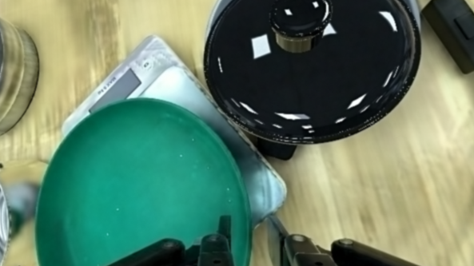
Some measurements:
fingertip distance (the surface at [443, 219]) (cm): 14
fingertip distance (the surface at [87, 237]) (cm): 15
